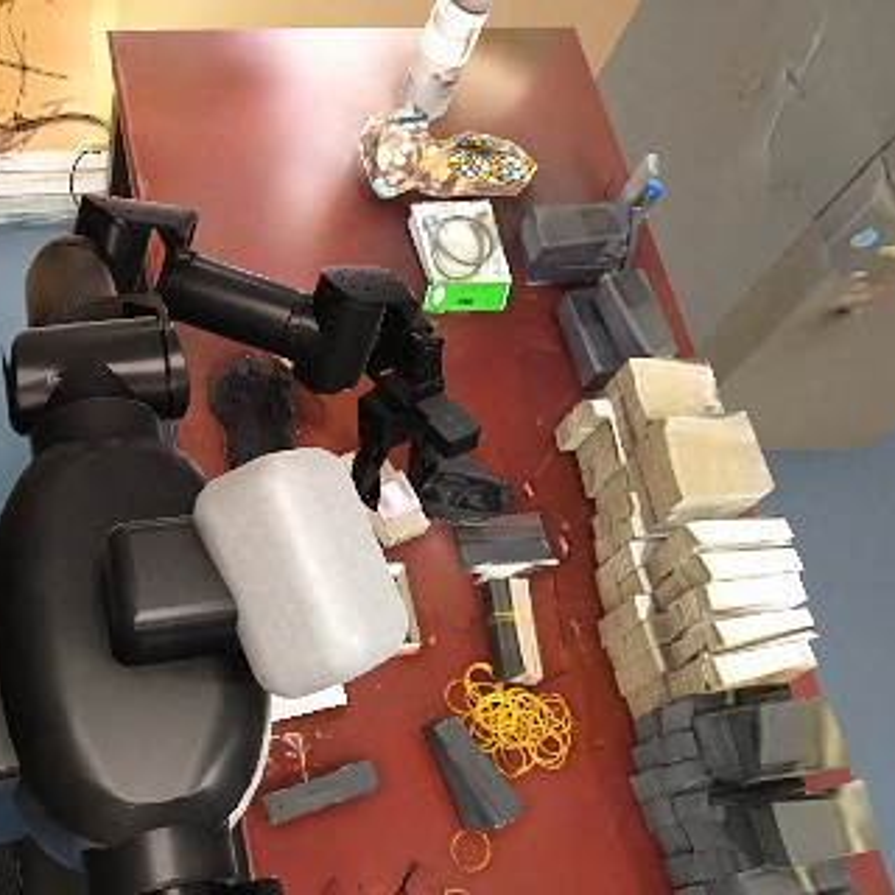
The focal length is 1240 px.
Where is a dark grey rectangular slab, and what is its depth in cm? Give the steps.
Location: (527, 543)
Opposite edges: (456, 551), (544, 534)
Size in pixels = sqrt((544 - 456)**2 + (551 - 534)**2) = 90 px
Physical size ~ 12.1 cm
Depth = focal length * physical size / size in pixels = 1240 * 12.1 / 90 = 166.7 cm
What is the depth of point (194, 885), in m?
0.812
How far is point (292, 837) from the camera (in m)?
1.396
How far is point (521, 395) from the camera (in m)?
1.728
